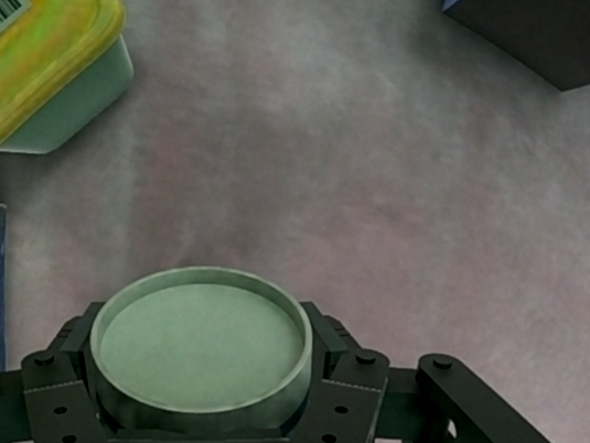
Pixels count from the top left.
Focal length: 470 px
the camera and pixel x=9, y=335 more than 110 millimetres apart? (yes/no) Yes
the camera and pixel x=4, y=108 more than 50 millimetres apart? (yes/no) Yes
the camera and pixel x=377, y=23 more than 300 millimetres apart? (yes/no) No
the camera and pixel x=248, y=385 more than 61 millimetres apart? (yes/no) Yes
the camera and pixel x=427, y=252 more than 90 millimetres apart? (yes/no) Yes
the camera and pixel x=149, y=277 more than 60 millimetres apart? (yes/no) Yes
